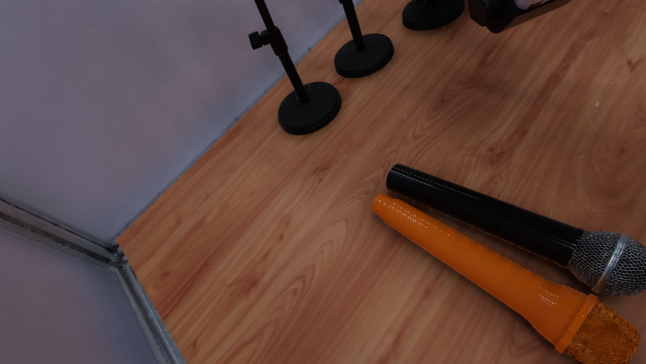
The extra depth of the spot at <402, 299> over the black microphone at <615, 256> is 84 mm.
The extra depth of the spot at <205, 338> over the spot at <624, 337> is 160 mm.
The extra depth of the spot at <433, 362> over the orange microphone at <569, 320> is 54 mm.
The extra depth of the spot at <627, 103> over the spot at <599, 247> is 108 mm.
